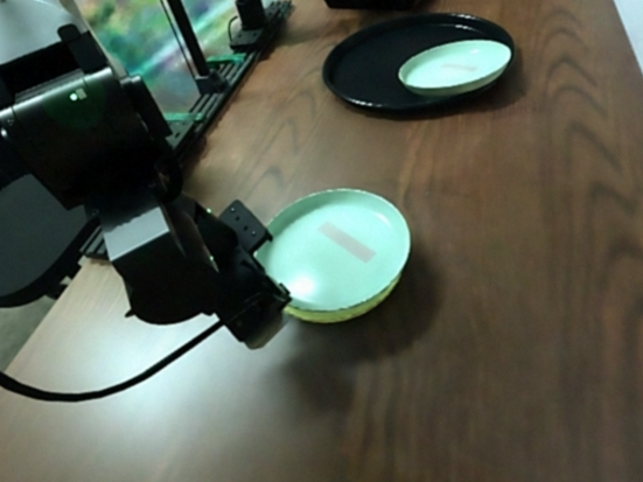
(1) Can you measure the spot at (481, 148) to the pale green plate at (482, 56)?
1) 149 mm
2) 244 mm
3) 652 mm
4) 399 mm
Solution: 2
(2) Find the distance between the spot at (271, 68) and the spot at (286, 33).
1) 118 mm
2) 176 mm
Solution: 2
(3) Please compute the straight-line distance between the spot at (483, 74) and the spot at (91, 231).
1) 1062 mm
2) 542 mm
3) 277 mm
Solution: 1
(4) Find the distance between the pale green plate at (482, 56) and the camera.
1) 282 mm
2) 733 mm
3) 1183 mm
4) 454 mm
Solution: 2
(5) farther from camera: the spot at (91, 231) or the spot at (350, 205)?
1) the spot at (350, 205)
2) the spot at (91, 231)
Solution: 2
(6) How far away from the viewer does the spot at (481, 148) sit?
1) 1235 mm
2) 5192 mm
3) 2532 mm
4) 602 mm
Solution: 4
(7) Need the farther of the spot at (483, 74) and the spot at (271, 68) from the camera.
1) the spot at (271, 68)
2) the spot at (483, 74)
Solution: 1
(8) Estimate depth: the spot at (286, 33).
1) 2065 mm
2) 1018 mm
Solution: 2
